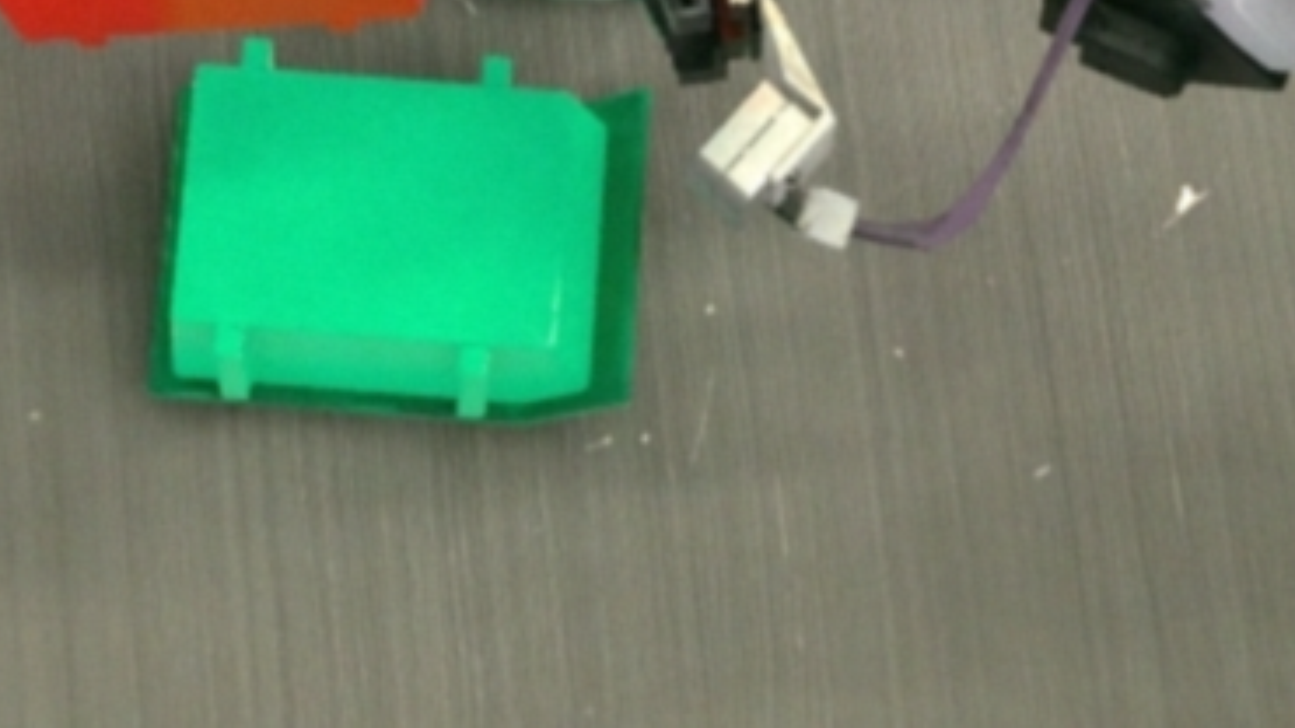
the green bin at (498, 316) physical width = 0.4 feet.
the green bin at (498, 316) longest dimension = 0.6 feet.
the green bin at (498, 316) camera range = 5.4 feet.
